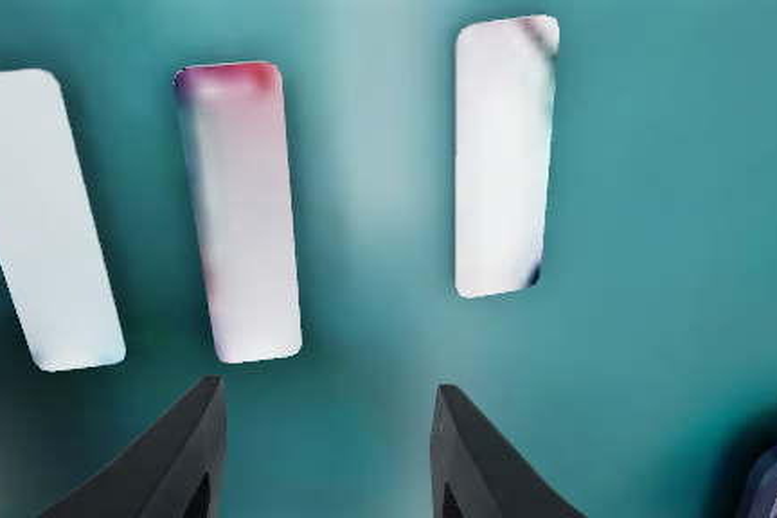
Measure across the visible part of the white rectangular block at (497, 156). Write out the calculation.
True size ≈ 1.9 cm
Edge pixels: (457, 156), (550, 156)
Apparent size = 550 − 457 = 93 px
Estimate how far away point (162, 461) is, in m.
0.077
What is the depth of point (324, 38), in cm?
12.2
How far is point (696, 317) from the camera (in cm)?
16.9
